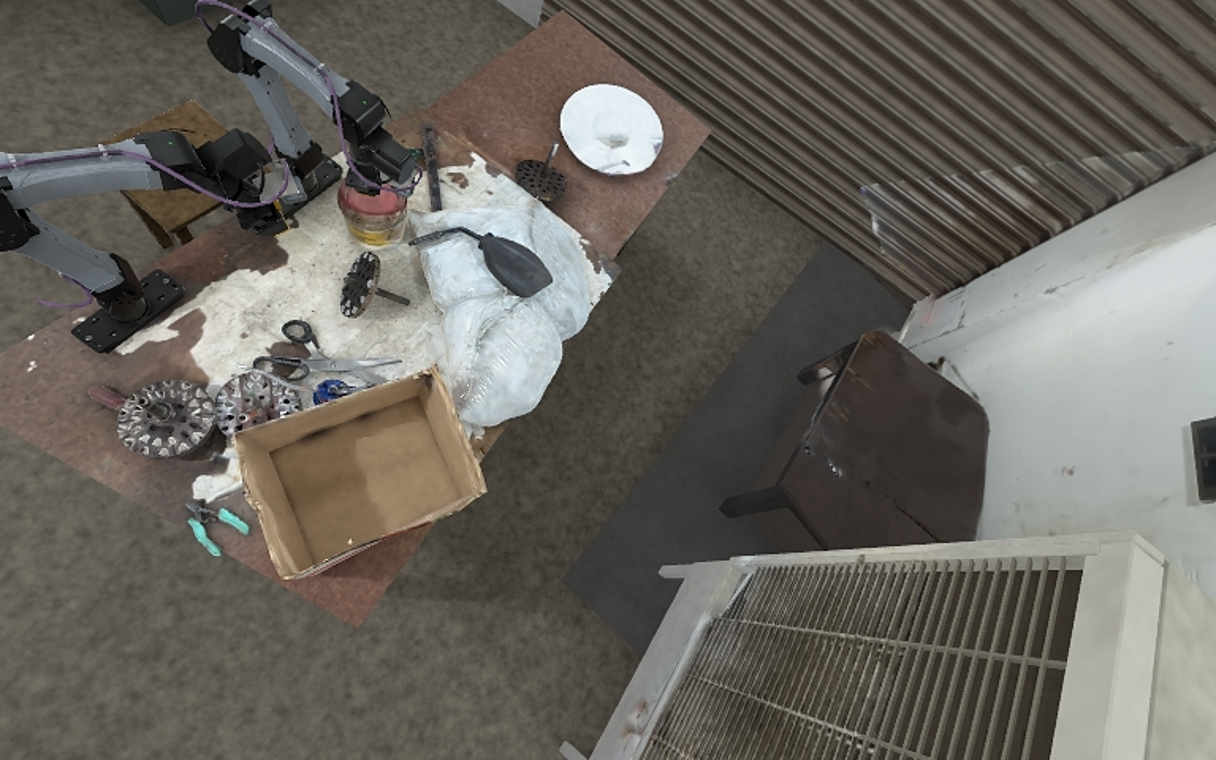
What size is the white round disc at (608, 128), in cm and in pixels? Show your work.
Physical size ≈ 32.8 cm
Endpoints: (563, 106), (658, 153)
Size in the image = √((658 − 563)² + (153 − 106)²) = 106 px
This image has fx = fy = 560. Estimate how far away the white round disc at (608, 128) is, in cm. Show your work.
Distance from the camera = focal length × physical size / size in the image = 560 × 32.8 / 106 = 173.3 cm
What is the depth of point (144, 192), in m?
1.603
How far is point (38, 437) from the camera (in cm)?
106.5
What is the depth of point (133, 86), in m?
2.176
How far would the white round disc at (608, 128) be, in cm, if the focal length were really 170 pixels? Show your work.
Distance from the camera = focal length × physical size / size in the image = 170 × 32.8 / 106 = 52.6 cm
